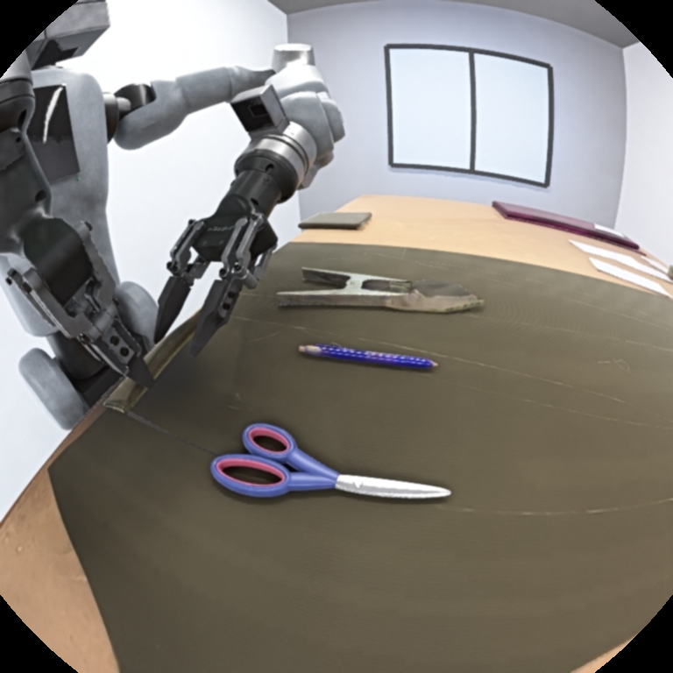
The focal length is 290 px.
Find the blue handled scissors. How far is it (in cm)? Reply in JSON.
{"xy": [308, 476], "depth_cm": 19.5}
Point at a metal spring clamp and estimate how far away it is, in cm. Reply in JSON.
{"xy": [357, 289], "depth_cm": 41.7}
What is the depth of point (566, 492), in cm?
16.1
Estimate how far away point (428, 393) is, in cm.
27.2
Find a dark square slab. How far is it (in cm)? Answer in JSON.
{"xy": [348, 223], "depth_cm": 78.2}
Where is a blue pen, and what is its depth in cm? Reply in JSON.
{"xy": [349, 352], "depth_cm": 31.4}
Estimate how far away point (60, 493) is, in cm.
16.2
